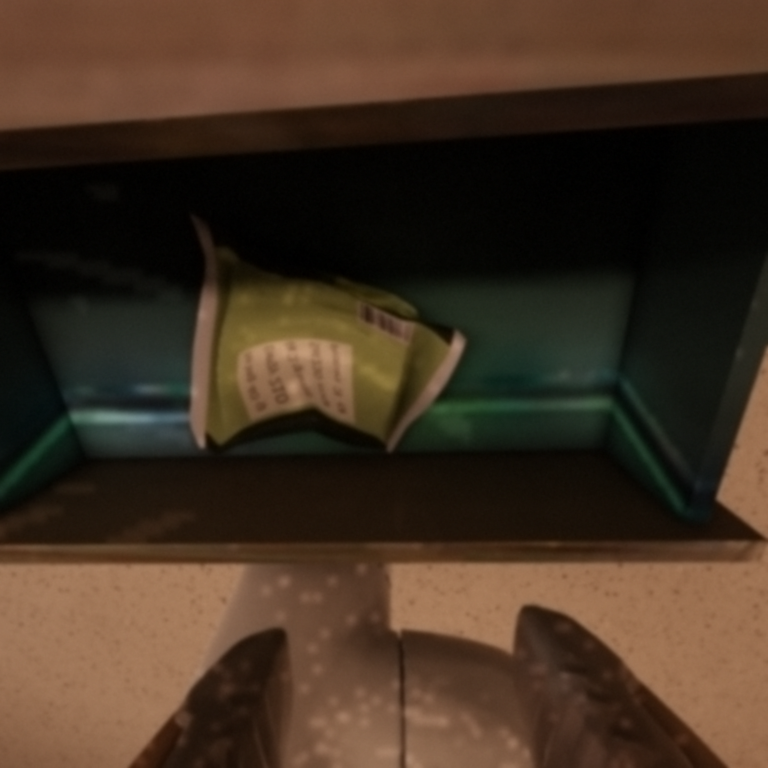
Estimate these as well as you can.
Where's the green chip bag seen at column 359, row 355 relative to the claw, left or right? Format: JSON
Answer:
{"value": "left"}
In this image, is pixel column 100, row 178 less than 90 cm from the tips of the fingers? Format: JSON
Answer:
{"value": true}
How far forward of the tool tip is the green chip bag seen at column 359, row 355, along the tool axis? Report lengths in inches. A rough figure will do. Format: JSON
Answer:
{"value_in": 8}
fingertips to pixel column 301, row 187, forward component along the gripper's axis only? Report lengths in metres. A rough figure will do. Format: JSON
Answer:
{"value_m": 0.23}
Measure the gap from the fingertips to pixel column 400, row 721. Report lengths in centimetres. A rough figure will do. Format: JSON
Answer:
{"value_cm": 20}
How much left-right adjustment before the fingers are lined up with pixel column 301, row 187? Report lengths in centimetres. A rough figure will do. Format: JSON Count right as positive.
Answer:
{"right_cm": -7}
